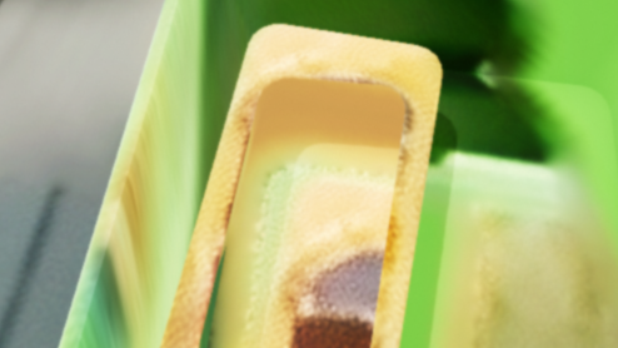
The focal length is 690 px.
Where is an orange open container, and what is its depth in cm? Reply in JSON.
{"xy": [340, 190], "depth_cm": 37.7}
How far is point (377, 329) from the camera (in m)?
0.28
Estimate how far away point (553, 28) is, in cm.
38.6
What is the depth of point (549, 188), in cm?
38.5
